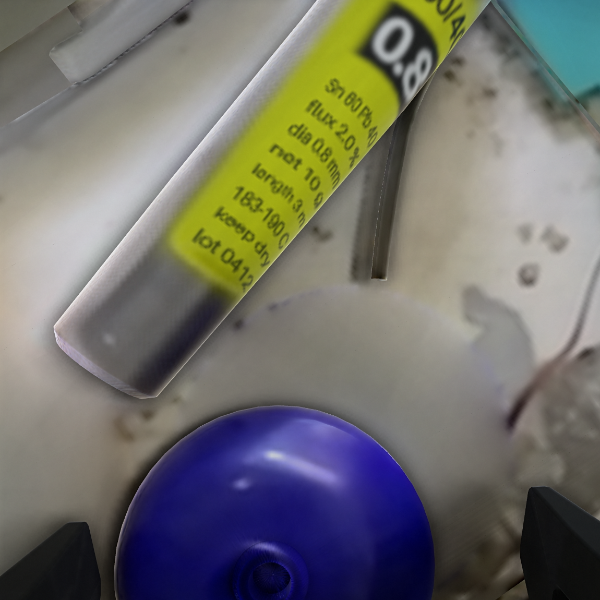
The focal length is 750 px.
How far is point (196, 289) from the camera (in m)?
0.105
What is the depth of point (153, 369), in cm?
10.9
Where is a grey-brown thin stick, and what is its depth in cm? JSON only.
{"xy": [382, 230], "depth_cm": 11.7}
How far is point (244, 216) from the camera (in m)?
0.103
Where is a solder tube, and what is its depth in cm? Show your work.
Pixel: (320, 93)
Edges: (215, 125), (318, 209)
Span in the image = sqrt((318 - 215)**2 + (209 - 125)**2) = 133 px
Actual span ~ 1.9 cm
Depth = focal length * actual span / span in the image = 750 * 1.9 / 133 = 10.7 cm
